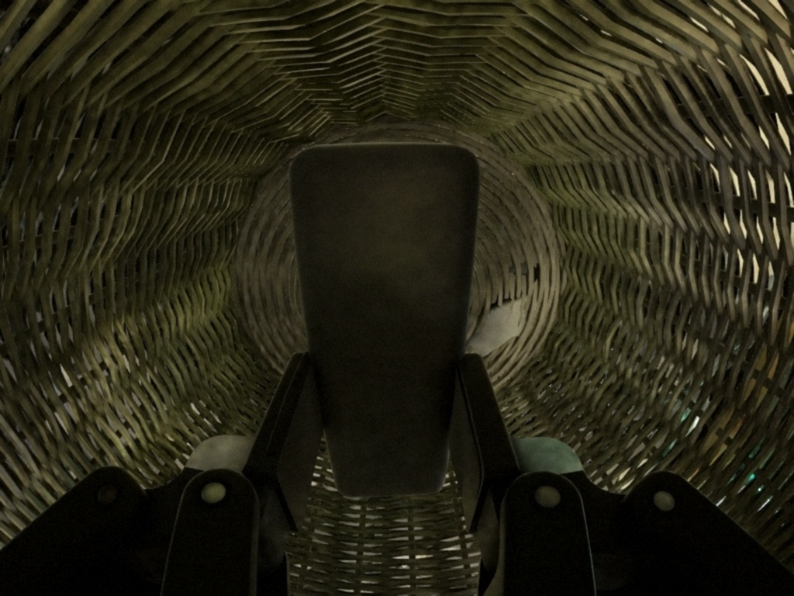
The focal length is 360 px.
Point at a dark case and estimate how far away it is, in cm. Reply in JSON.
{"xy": [392, 214], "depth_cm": 6.1}
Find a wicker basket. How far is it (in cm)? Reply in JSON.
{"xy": [503, 86], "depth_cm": 8.8}
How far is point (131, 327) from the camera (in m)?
0.110
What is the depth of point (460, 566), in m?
0.323
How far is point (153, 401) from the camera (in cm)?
12.8
